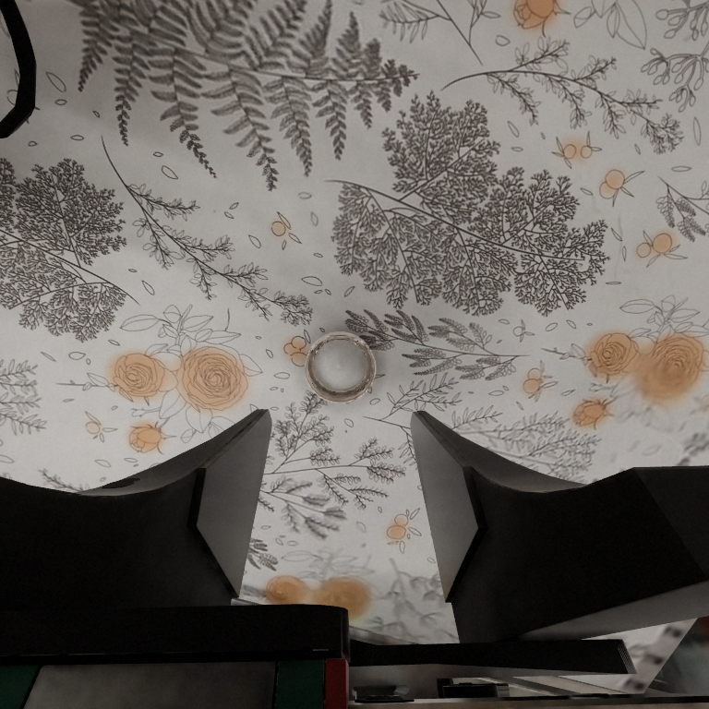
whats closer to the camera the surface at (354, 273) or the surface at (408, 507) the surface at (354, 273)
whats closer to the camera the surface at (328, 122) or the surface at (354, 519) the surface at (328, 122)
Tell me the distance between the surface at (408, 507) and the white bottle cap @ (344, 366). 10.7 cm
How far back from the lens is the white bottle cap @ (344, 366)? 20.1 cm
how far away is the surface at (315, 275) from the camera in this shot 18.9 cm
